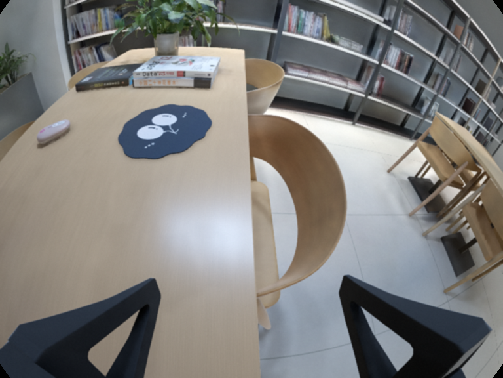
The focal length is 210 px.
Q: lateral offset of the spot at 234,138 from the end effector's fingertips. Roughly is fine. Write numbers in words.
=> Left by three centimetres.
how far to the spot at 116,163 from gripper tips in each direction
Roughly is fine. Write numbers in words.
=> Left by twenty-five centimetres, up by three centimetres, forward by twenty-six centimetres.
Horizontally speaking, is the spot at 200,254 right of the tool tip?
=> No.
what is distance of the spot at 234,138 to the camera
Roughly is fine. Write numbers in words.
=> Forty-three centimetres.
